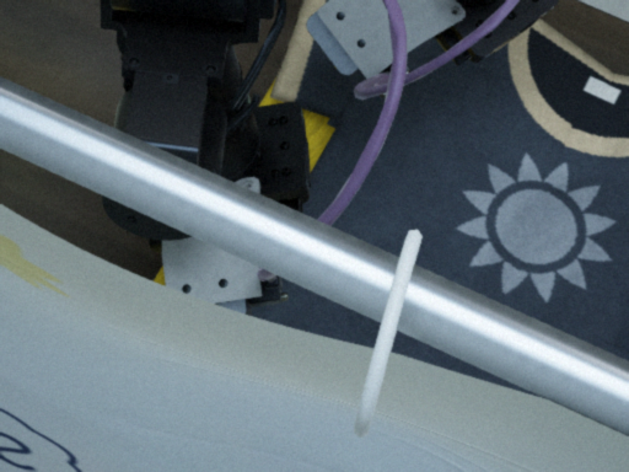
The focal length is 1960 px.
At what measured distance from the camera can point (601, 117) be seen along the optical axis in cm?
127.9

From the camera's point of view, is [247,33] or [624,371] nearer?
[624,371]

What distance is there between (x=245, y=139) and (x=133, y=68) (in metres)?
0.11

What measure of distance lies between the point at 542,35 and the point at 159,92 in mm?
421

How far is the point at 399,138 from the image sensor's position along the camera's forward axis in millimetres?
1266

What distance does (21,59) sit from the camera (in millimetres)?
1392

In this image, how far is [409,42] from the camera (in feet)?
3.72

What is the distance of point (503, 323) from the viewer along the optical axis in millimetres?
454

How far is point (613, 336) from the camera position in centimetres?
121.8

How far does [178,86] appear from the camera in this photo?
3.146 feet

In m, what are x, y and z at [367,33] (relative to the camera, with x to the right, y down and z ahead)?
(0.031, -0.117, 1.138)

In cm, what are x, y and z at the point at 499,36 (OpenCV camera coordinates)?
(10.8, -11.6, 114.4)

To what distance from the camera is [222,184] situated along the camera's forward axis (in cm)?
46.5

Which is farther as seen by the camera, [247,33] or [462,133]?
[462,133]

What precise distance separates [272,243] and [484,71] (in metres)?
0.84

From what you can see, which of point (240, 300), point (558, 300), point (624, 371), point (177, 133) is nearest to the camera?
point (624, 371)

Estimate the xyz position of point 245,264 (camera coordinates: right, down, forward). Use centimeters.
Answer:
(-3.7, 1.5, 104.9)

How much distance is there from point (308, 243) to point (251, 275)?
589mm

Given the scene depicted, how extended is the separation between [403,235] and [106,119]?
25.8cm

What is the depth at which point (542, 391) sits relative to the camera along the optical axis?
0.46 metres

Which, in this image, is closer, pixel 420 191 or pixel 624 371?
pixel 624 371

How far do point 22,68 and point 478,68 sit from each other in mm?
329

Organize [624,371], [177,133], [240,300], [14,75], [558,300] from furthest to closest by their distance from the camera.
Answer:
[14,75]
[558,300]
[240,300]
[177,133]
[624,371]
